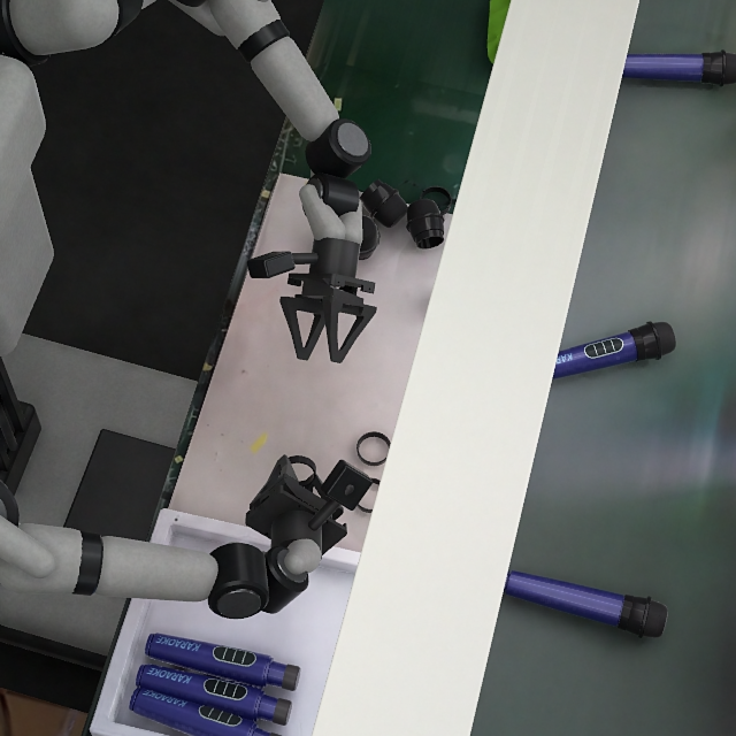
(1) So how much further back is the blue microphone at pixel x=634, y=345 than the surface at x=528, y=152, then (metres)? Round it.
Solution: 1.4 meters
(2) The surface at x=612, y=372 — depth (metres)? Round it.
Solution: 2.2 meters
(3) What's the camera depth reading for the surface at x=592, y=708 (metres)? Round it.
Solution: 2.0 meters
(4) Work out how far the surface at x=628, y=466 is from the surface at x=211, y=276. Measure in metres. Round it.
Solution: 1.2 meters
(5) How far away from the viewer does the surface at x=628, y=466 sit (metres)? Round it.
Solution: 2.2 meters
(6) Which is farther away in this picture, the surface at x=492, y=10 or the surface at x=211, y=276?
Solution: The surface at x=211, y=276
(7) What's the range from the camera to the surface at x=192, y=706 (metres)? Round it.
Solution: 2.0 meters
